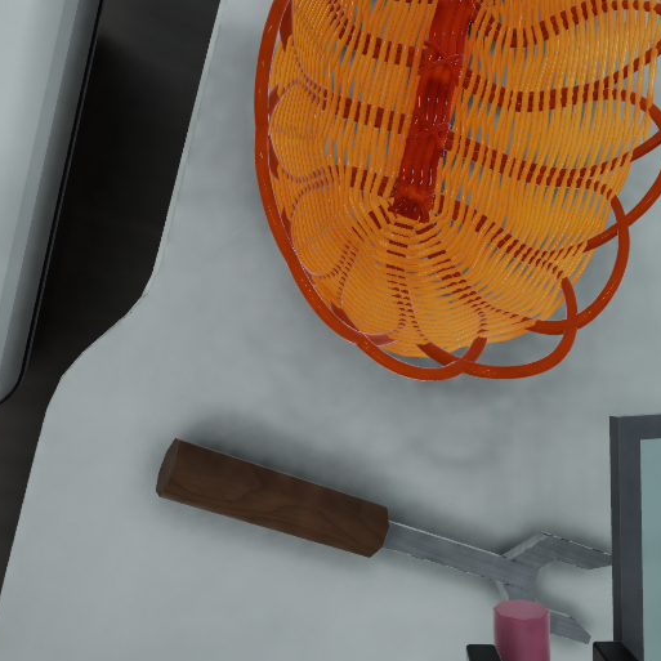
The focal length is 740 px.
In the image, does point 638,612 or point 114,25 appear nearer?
point 638,612

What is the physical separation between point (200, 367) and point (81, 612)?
77mm

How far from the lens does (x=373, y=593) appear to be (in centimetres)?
23.8

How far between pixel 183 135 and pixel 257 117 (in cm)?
81.2

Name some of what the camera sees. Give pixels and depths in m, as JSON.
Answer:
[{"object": "orange basket", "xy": [391, 312], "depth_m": 0.220}]

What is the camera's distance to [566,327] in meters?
0.21

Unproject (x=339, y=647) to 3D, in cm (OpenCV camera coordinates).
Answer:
(0.3, 10.1, 23.4)

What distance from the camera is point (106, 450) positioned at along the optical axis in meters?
0.21

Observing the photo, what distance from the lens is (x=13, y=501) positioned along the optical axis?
88.5cm

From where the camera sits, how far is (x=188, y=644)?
0.22 metres

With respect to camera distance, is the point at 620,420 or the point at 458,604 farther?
the point at 458,604

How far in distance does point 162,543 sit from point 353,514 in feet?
0.19

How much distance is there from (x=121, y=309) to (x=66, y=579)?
749 millimetres

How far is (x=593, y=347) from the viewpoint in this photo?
0.27 metres

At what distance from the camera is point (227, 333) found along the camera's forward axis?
0.22m

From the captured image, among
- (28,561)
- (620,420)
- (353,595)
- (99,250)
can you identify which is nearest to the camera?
(620,420)

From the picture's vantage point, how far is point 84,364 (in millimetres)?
211

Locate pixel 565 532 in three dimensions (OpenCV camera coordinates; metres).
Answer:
(0.083, 0.072, 0.261)
